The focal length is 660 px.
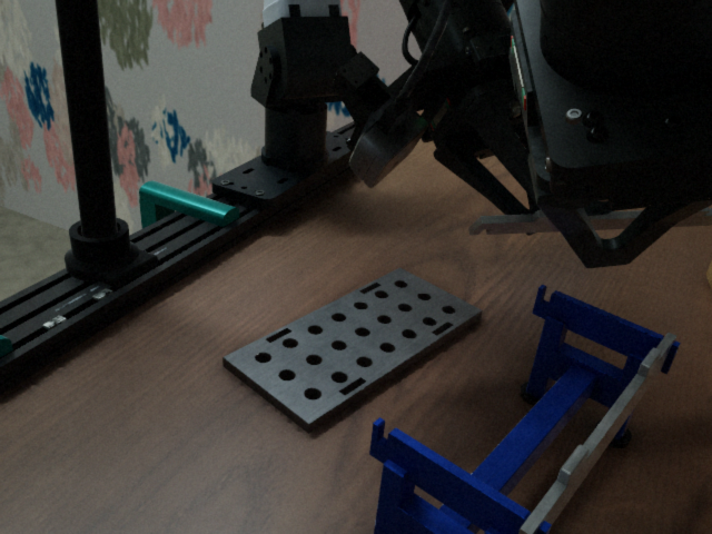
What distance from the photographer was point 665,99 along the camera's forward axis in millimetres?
181

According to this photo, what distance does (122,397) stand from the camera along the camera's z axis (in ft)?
1.340

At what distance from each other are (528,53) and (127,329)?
359 millimetres

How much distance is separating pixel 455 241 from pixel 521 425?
0.291 metres

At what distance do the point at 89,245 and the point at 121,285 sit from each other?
3.8 centimetres

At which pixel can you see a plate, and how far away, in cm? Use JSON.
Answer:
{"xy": [387, 322], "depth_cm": 49.5}

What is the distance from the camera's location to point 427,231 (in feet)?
2.088

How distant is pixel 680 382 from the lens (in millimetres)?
464

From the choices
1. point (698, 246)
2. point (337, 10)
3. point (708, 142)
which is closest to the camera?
point (708, 142)

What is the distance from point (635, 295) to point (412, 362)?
23.2 cm

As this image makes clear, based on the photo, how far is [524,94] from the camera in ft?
0.686

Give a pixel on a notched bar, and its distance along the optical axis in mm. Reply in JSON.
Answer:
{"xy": [525, 226], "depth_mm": 389}

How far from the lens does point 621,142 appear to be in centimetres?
17.5

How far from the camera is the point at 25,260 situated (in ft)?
6.288

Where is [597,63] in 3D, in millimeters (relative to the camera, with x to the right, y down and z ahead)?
(66, -56, 180)

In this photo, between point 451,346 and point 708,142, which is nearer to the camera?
point 708,142

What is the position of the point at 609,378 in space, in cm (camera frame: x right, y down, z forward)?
(15.1, 6.7, 39.2)

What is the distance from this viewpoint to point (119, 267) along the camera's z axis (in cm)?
48.7

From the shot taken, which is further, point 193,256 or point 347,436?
point 193,256
